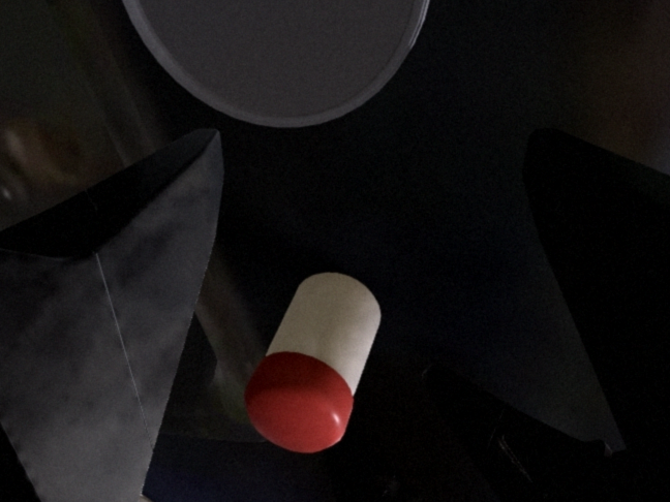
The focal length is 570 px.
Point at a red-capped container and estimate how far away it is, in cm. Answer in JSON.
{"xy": [290, 415], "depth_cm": 21.3}
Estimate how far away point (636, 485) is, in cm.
23.1
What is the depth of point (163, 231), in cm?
8.1
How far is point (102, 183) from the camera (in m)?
0.081
